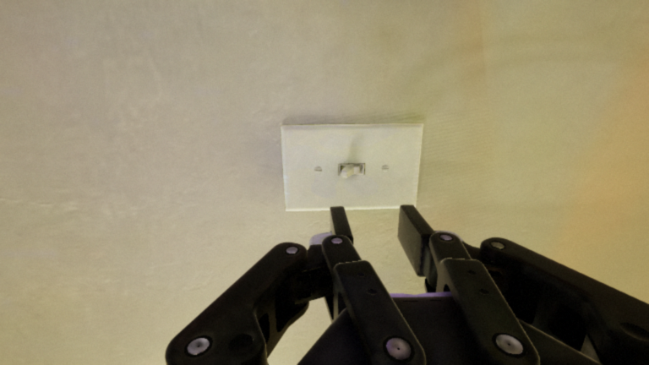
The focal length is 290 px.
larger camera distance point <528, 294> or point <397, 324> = Point <528, 294>.
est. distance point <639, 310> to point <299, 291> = 0.101 m.
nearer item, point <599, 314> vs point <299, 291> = Point <599, 314>.
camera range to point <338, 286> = 0.092 m.
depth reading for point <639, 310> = 0.081 m.
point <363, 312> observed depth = 0.075 m.
